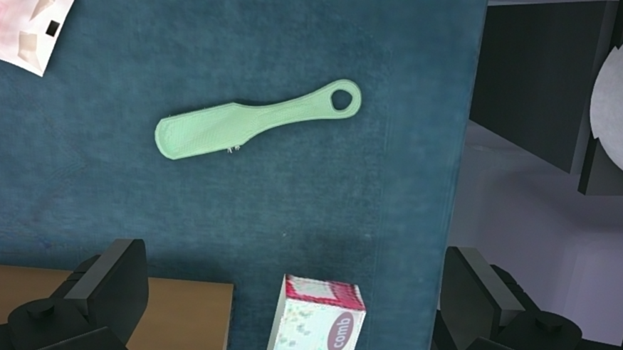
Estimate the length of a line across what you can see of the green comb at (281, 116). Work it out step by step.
True size: about 16.6 cm
Edges: (156, 143), (361, 99)
Apparent size = sqrt((361 - 156)^2 + (143 - 99)^2) = 210 px
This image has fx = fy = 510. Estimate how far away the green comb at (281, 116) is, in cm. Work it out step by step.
Depth = focal length * true size / apparent size = 510 * 16.6 / 210 = 40.3 cm
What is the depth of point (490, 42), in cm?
61.4
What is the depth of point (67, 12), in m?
0.383
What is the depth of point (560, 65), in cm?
46.1
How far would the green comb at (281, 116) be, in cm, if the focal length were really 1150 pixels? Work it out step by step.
Depth = focal length * true size / apparent size = 1150 * 16.6 / 210 = 90.9 cm
